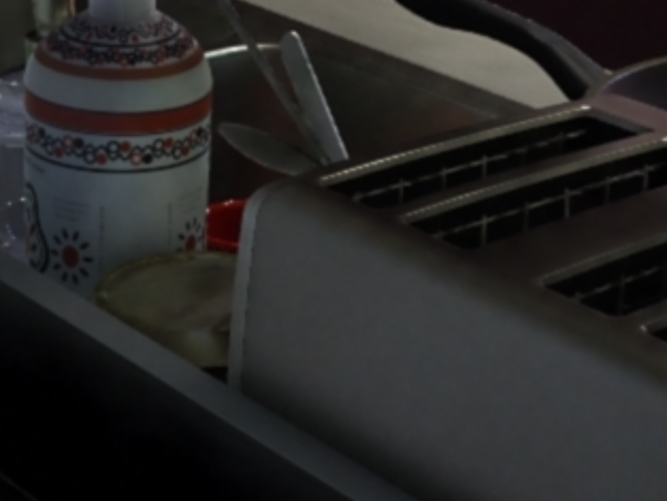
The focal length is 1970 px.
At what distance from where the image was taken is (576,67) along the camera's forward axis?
1.306 m

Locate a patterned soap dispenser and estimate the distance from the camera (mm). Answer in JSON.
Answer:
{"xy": [109, 178], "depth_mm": 888}

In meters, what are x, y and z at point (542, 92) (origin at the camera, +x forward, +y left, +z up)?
(1.431, -0.152, 0.115)

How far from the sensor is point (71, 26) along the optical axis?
897 mm

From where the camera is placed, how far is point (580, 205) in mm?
782

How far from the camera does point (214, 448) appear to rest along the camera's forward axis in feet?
2.475

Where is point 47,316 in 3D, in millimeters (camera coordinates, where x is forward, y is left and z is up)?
(834, 120, -28)

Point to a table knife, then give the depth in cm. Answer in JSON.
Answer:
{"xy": [320, 124], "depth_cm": 92.0}

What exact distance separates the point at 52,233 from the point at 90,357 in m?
0.113

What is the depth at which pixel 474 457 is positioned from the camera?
0.664 meters

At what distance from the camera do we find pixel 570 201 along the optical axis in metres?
0.777

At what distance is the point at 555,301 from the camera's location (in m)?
0.650

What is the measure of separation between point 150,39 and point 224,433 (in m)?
0.222

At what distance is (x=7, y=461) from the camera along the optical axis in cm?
89.8

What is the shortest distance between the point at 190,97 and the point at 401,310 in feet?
0.802
